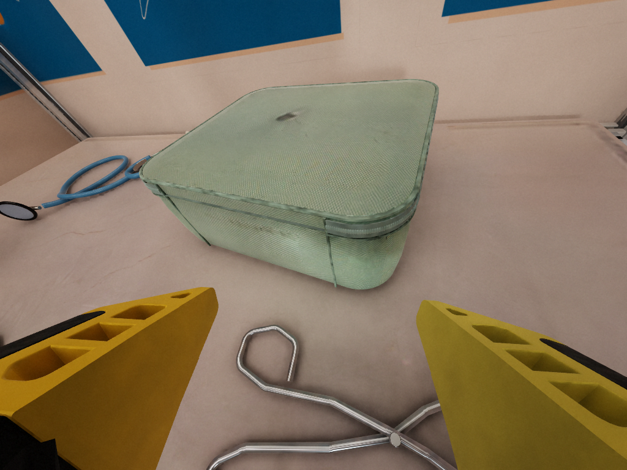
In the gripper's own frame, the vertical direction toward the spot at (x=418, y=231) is down.
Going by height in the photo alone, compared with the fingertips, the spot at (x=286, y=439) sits lower.
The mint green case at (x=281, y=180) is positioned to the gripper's left.
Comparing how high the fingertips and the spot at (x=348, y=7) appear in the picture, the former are lower.
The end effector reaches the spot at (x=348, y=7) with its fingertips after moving 30 millimeters right, 219 millimeters up and 331 millimeters forward.
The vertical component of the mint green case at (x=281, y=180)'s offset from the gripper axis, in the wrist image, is 40 millimeters up.
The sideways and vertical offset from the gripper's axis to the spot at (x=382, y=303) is 54 millimeters right and 59 millimeters down.
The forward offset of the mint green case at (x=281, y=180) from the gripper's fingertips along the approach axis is 71 millimeters.
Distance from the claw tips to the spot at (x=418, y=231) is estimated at 164 millimeters.
